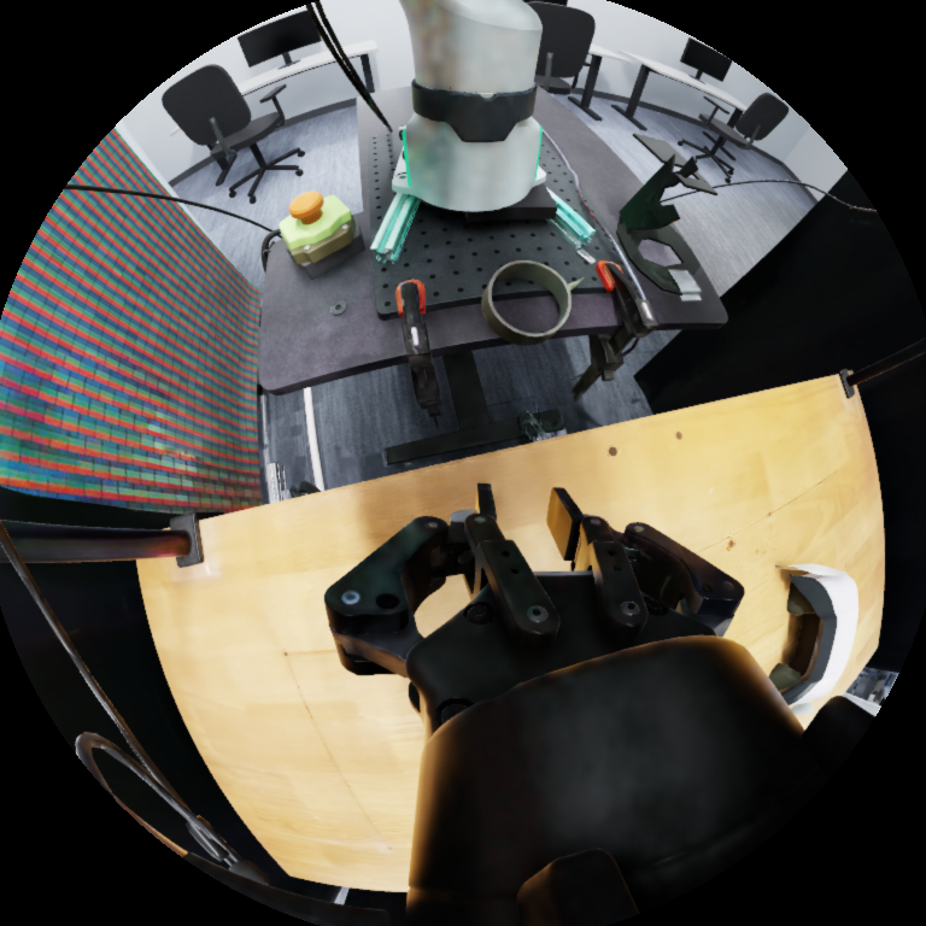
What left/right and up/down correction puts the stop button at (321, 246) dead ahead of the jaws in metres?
left: 0.185 and up: 0.207
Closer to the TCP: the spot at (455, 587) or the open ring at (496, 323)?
spot at (455, 587)
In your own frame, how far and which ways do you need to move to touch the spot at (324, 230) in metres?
left: 0.179, up: 0.223 and forward: 0.185
